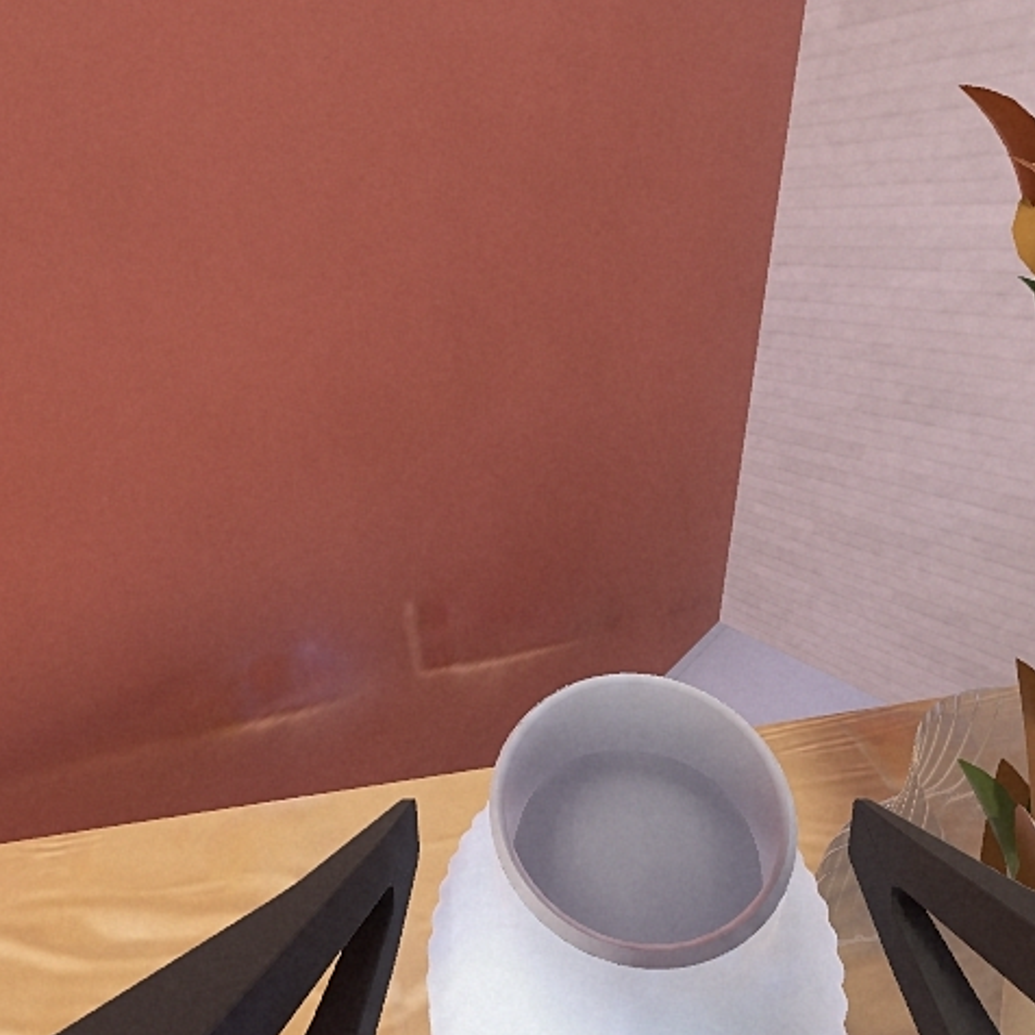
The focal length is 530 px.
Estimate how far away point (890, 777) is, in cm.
36.6
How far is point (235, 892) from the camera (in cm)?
30.4
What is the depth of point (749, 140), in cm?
98.2
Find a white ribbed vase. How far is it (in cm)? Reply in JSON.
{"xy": [568, 999], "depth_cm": 8.9}
